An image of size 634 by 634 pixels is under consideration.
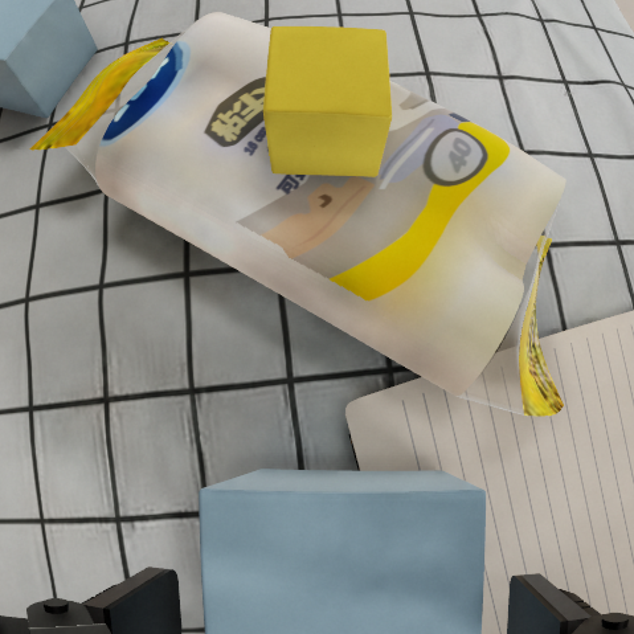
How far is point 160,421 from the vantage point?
0.190 metres

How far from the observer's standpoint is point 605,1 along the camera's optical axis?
246 millimetres

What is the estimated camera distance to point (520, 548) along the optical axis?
0.169 m

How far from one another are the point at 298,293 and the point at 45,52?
18.0cm

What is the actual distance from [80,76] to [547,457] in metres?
0.293

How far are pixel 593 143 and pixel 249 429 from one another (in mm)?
210

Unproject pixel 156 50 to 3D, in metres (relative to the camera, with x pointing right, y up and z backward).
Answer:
(-0.072, 0.117, -0.198)

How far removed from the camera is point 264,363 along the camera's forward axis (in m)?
0.194

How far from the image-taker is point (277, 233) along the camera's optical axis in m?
0.160

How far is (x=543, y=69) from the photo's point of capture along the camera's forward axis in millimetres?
230

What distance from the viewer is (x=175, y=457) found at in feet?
0.613

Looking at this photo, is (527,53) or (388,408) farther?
(527,53)

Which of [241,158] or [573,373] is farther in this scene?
[573,373]

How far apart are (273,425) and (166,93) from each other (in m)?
0.132

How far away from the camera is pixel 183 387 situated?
0.192 metres

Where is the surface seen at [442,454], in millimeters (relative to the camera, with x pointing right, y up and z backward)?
(46, -51, -179)

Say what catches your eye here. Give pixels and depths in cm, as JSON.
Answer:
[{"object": "small light blue block", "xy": [15, 33], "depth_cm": 18.5}, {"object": "yellow block", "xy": [339, 95], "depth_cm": 13.0}, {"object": "white package", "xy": [485, 203], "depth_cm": 16.2}]

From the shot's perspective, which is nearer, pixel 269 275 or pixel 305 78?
pixel 305 78
